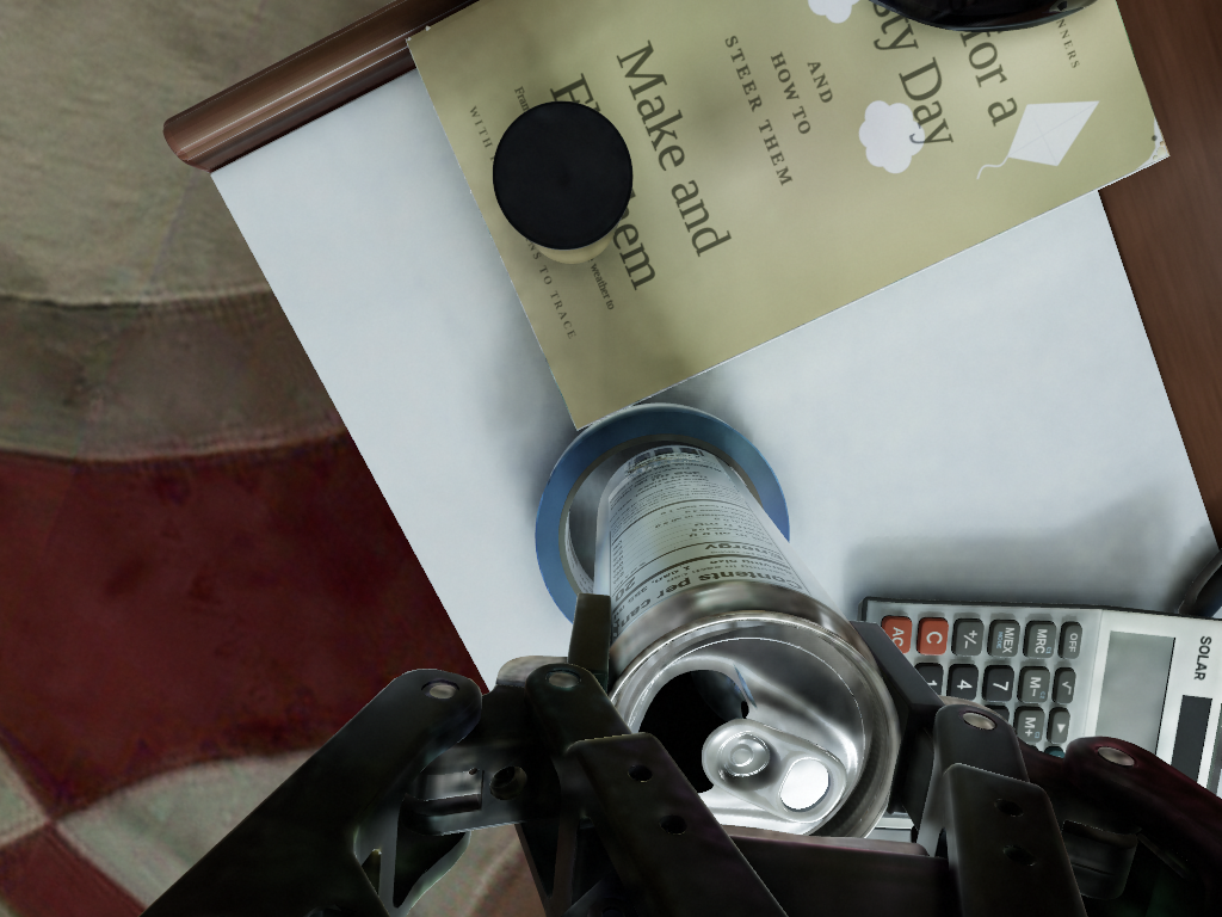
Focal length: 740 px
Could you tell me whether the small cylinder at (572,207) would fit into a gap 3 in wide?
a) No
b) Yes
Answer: b
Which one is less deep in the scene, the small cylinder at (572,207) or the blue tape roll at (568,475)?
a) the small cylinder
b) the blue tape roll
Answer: a
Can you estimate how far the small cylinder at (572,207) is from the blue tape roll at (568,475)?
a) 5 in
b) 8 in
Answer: a
